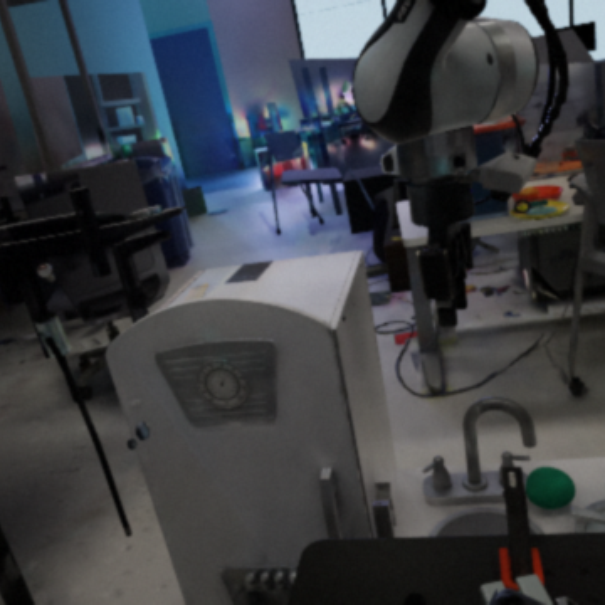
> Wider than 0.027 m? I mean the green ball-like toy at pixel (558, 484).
yes
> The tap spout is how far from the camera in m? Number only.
0.856
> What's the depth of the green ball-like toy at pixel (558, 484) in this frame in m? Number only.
0.839
